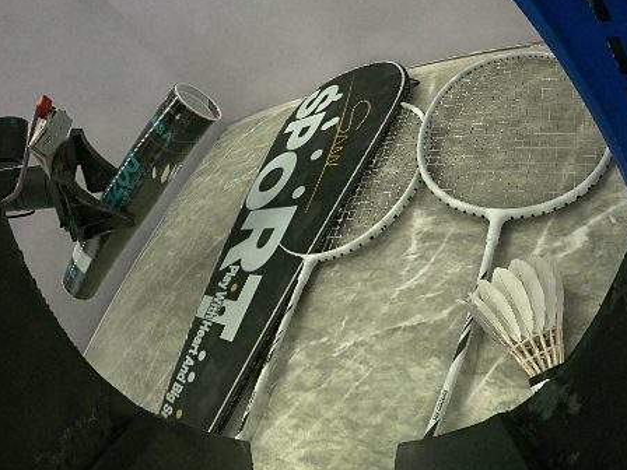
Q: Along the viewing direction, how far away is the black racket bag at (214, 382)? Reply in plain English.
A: The black racket bag at (214, 382) sits about 337 millimetres away.
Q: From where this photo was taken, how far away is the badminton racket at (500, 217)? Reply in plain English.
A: It's roughly 255 millimetres from the lens.
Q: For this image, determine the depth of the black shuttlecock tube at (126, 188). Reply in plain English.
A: Approximately 414 millimetres.
